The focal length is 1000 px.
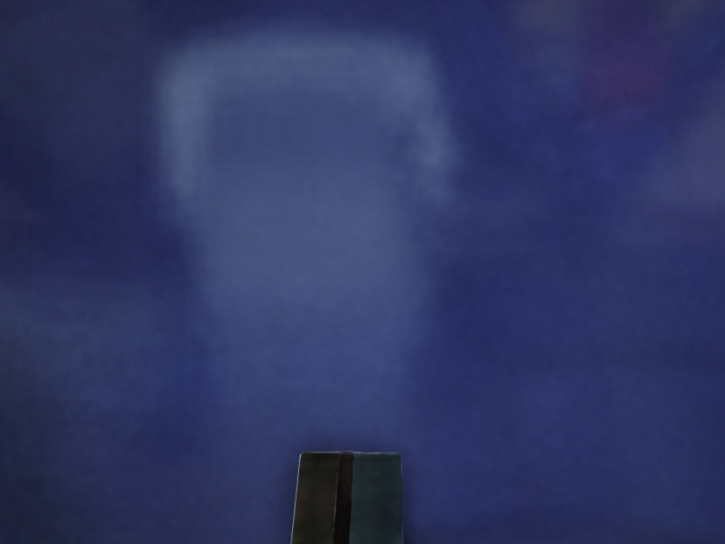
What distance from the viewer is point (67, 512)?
0.15m

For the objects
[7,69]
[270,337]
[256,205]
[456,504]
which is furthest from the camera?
[7,69]

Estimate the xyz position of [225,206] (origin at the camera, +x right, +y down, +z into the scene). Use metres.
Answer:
(-0.026, -0.012, 0.192)

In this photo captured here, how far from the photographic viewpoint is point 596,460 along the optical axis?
15.0 cm

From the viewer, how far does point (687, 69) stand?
218mm

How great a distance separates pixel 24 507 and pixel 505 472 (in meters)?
0.07

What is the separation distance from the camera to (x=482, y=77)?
0.22 m

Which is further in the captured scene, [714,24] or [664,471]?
[714,24]

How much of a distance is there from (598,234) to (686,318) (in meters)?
0.02

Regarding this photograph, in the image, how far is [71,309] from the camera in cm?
17.6

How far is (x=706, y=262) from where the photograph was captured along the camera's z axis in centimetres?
17.7

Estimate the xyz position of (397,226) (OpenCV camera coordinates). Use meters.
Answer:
(0.007, -0.009, 0.187)

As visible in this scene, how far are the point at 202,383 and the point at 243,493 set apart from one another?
0.02m

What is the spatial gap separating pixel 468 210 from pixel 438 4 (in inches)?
2.84

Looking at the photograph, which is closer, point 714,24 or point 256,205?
point 256,205

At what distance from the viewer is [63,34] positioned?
23.6 centimetres

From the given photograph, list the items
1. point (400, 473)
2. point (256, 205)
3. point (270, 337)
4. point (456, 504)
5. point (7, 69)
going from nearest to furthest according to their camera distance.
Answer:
point (400, 473), point (456, 504), point (270, 337), point (256, 205), point (7, 69)

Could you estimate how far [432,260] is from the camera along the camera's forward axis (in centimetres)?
18.0

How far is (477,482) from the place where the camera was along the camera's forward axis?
0.15m

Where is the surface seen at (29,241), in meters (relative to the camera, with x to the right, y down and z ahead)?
(-0.062, -0.006, 0.188)

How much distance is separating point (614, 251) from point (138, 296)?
85mm

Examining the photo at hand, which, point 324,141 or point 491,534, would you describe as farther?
point 324,141

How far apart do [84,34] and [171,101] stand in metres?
0.04
